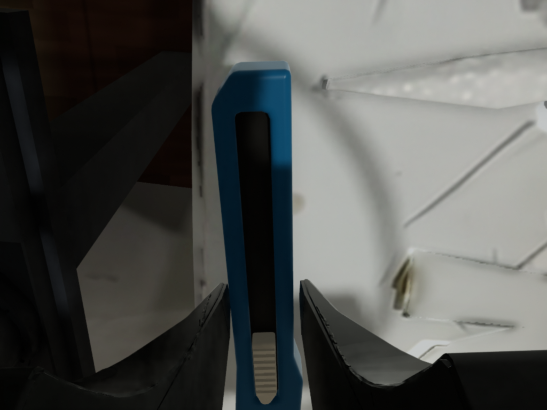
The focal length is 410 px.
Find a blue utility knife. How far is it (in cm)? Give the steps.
Pixel: (262, 242)
Edge pixels: (223, 237), (292, 234)
Size in pixels = √((292 - 223)² + (237 - 234)²) = 69 px
Actual size ≈ 2.0 cm
Depth = focal length · actual size / size in pixels = 410 · 2.0 / 69 = 11.9 cm
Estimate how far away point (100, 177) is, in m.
0.26
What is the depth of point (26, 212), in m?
0.15
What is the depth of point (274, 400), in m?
0.16
